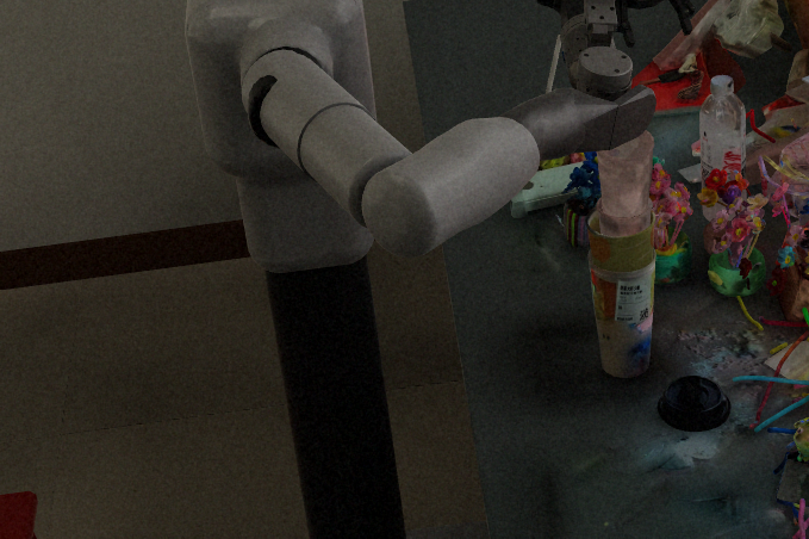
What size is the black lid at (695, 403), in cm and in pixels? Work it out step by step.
Physical size: about 8.8 cm
Edges: (657, 403), (730, 403)
Size in the image = 730 - 657 = 73 px
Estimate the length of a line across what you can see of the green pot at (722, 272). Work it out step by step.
Physical size: about 13.1 cm
Edges: (736, 296), (739, 198)
Size in the image = sqrt((739 - 736)^2 + (296 - 198)^2) = 98 px
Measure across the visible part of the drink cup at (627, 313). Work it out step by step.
Physical size: about 7.1 cm
Edges: (594, 313), (652, 313)
Size in the image = 652 - 594 = 58 px
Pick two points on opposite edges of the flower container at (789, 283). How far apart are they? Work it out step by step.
Physical size: about 15.7 cm
Edges: (800, 321), (808, 200)
Size in the image = sqrt((808 - 800)^2 + (321 - 200)^2) = 121 px
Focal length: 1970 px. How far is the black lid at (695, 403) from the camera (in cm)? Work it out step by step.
Distance = focal length * physical size / size in the image = 1970 * 8.8 / 73 = 237.5 cm
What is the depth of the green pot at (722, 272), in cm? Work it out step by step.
Distance = focal length * physical size / size in the image = 1970 * 13.1 / 98 = 263.3 cm
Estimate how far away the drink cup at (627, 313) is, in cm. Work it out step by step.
Distance = focal length * physical size / size in the image = 1970 * 7.1 / 58 = 241.2 cm
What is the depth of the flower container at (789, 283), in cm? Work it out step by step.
Distance = focal length * physical size / size in the image = 1970 * 15.7 / 121 = 255.6 cm
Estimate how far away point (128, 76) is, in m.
4.013
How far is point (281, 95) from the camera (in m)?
2.019
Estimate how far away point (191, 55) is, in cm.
219.8
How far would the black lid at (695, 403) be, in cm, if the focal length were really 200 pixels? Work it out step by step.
Distance = focal length * physical size / size in the image = 200 * 8.8 / 73 = 24.1 cm
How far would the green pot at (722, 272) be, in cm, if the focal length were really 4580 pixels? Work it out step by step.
Distance = focal length * physical size / size in the image = 4580 * 13.1 / 98 = 612.2 cm
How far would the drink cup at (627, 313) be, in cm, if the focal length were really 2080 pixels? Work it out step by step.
Distance = focal length * physical size / size in the image = 2080 * 7.1 / 58 = 254.6 cm
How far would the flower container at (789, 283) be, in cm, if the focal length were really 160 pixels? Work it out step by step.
Distance = focal length * physical size / size in the image = 160 * 15.7 / 121 = 20.8 cm
